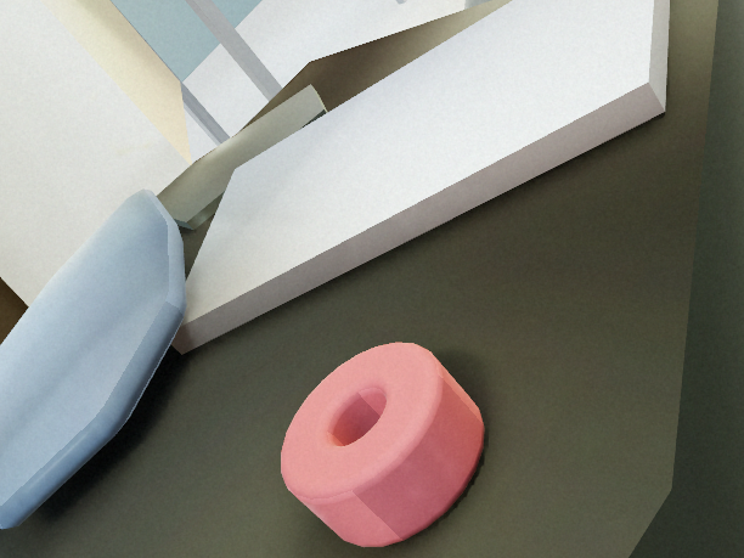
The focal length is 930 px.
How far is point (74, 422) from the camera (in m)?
0.222
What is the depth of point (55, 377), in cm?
23.8
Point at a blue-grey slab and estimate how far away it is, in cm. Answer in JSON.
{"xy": [57, 385], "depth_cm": 23.5}
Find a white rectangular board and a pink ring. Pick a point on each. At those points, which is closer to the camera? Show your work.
White rectangular board: at (490, 135), depth ≈ 21.2 cm
Pink ring: at (401, 458), depth ≈ 14.1 cm
Compare the depths: 14.1 < 21.2
Closer: pink ring
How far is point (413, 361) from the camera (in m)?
0.154
